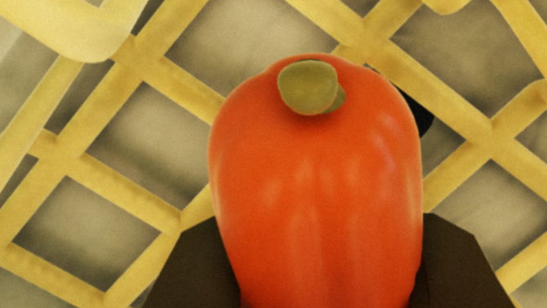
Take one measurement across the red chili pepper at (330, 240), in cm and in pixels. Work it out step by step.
Real size ~ 2.6 cm
Edge pixels: (227, 256), (422, 226)
Size in pixels = sqrt((422 - 227)**2 + (256 - 226)**2) = 197 px
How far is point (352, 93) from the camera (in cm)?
9.5
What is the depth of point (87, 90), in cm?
14.0
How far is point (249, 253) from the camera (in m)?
0.098
